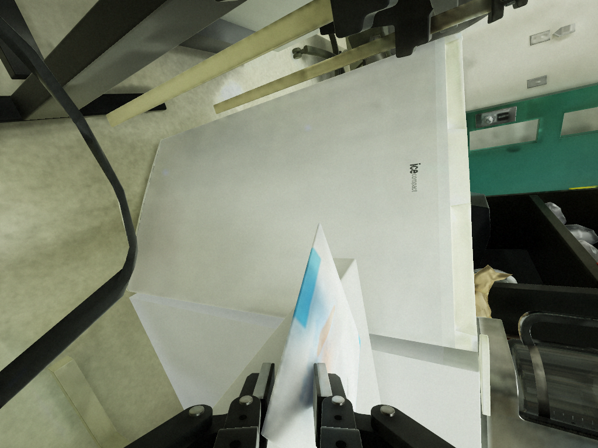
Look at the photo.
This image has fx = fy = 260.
how far the surface at <312, 419> from the surface at <262, 389>
0.05 m.

What's the range from the camera to the surface at <262, 389>?
0.12 m.

Please tell me the depth of the surface at <253, 165> as seen from the camera.
0.57 m.

how far the surface at <387, 170> from the surface at <253, 165>
0.29 m.

How much farther than the surface at <312, 419> is the surface at <387, 170> from the camera?
0.26 m.

Which is closer to the camera if you compare the surface at <395, 239> and the surface at <211, 152>?
The surface at <395, 239>.

Tell me the distance between the camera and the surface at <438, 325>.
0.33 m.

